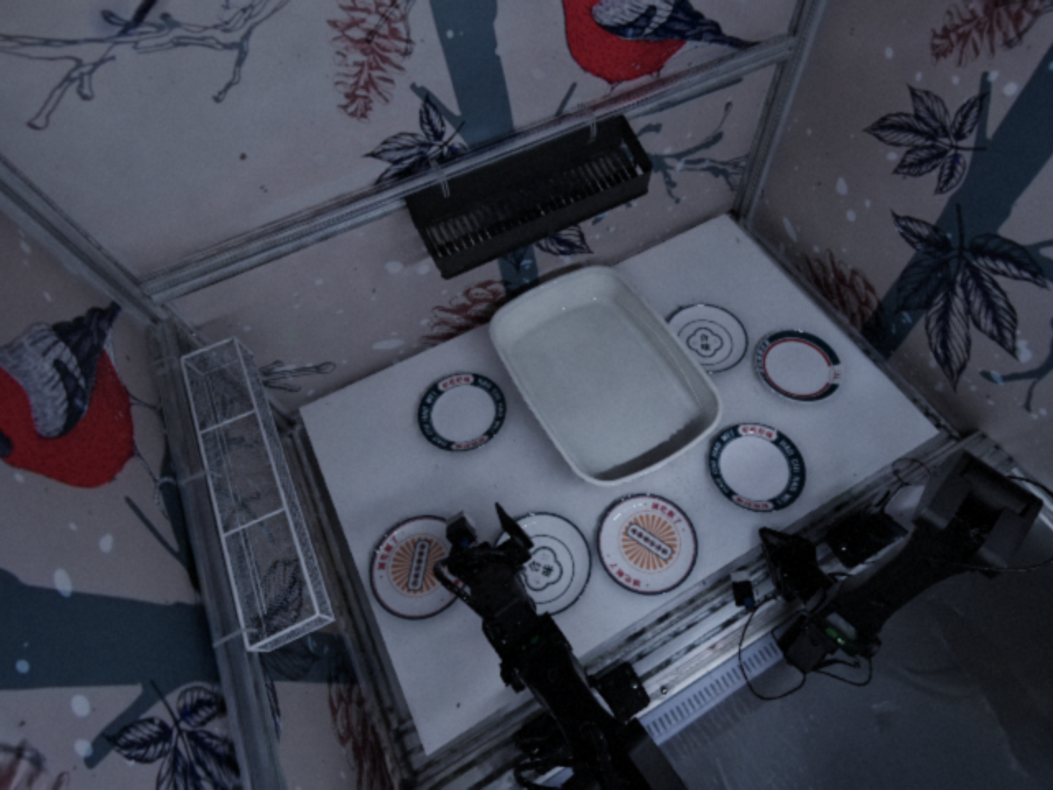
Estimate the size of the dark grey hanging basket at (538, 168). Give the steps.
Physical size ≈ 40.7 cm
Opposite edges: (422, 241), (643, 146)
Size in the image = √((643 − 422)² + (241 − 146)²) = 241 px
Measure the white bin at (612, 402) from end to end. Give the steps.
Physical size ≈ 45.9 cm
Opposite edges: (545, 281), (666, 463)
Size in the image = √((666 − 545)² + (463 − 281)²) = 219 px
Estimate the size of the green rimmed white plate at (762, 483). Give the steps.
Physical size ≈ 17.9 cm
Opposite edges: (722, 432), (792, 502)
Size in the image = √((792 − 722)² + (502 − 432)²) = 99 px
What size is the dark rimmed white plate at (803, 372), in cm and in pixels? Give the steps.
Physical size ≈ 18.2 cm
Opposite edges: (755, 366), (844, 366)
Size in the image = 844 − 755 = 89 px
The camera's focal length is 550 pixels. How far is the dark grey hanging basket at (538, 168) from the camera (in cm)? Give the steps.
Distance = focal length × physical size ÷ size in the image = 550 × 40.7 ÷ 241 = 92.9 cm
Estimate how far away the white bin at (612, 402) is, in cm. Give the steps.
Distance = focal length × physical size ÷ size in the image = 550 × 45.9 ÷ 219 = 115.3 cm
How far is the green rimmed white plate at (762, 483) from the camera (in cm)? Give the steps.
Distance = focal length × physical size ÷ size in the image = 550 × 17.9 ÷ 99 = 99.4 cm
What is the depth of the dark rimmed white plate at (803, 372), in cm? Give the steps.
Distance = focal length × physical size ÷ size in the image = 550 × 18.2 ÷ 89 = 112.5 cm
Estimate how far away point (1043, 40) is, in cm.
69.5
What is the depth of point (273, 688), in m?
0.685
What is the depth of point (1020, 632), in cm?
90.7
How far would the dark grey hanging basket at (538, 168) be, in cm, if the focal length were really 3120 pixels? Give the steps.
Distance = focal length × physical size ÷ size in the image = 3120 × 40.7 ÷ 241 = 526.9 cm
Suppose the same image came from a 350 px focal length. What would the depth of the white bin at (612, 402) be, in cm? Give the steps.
Distance = focal length × physical size ÷ size in the image = 350 × 45.9 ÷ 219 = 73.4 cm
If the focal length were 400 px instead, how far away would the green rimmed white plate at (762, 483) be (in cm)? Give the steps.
Distance = focal length × physical size ÷ size in the image = 400 × 17.9 ÷ 99 = 72.3 cm
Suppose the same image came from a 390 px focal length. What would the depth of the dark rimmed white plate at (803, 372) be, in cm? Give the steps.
Distance = focal length × physical size ÷ size in the image = 390 × 18.2 ÷ 89 = 79.8 cm
